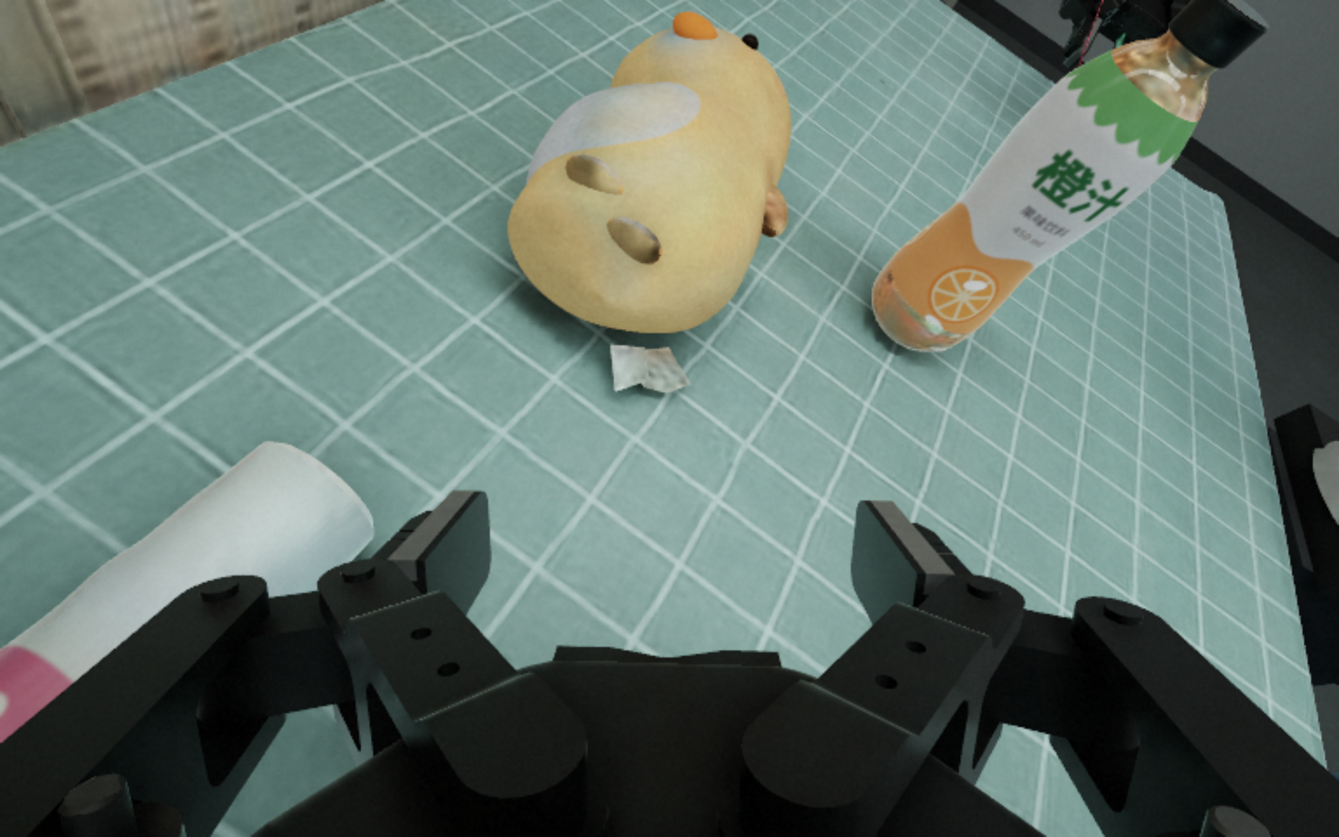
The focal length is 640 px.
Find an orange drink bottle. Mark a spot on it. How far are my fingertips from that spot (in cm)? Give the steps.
Where the fingertips would meet: pixel (671, 523), depth ≈ 15.5 cm
Orange drink bottle: pixel (1052, 171), depth ≈ 28.9 cm
Forward = object depth − fingertip depth = 28.9 − 15.5 = 13.4 cm
Right of the fingertips ≈ 17.3 cm
Down from the fingertips ≈ -13.7 cm
Total distance = √(forward² + right² + down²) = √(13.4² + 17.3² + (-13.7)²) = 25.8 cm
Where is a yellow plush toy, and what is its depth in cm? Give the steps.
Location: (684, 217)
Edges: (571, 105), (756, 248)
Size in pixels = √((756 − 571)² + (248 − 105)²) = 234 px
Real size ≈ 10.3 cm
Depth = focal length × real size / size in pixels = 640 × 10.3 / 234 = 28.2 cm
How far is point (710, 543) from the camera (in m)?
0.28
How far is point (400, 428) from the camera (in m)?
0.26
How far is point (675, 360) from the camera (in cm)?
31.8
